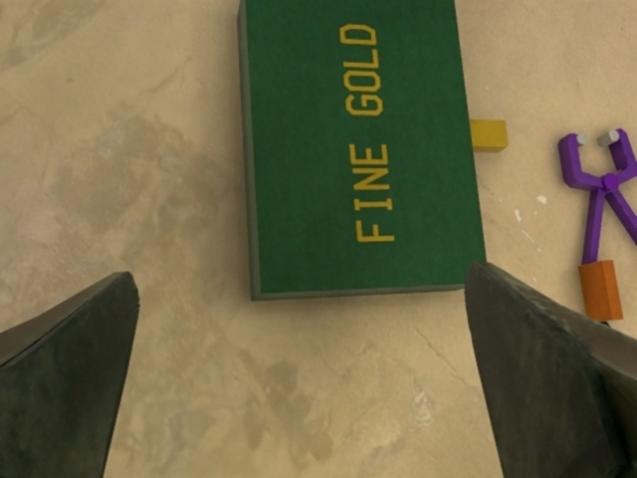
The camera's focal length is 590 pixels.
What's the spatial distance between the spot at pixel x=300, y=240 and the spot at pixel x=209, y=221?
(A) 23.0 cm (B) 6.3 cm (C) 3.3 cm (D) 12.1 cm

B

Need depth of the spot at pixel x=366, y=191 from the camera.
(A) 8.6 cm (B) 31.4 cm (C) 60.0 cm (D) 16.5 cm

B

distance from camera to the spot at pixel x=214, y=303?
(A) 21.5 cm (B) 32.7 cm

B

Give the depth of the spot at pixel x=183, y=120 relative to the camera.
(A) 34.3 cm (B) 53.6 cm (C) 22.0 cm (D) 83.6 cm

A

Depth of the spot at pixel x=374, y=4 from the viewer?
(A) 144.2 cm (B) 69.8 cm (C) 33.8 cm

C

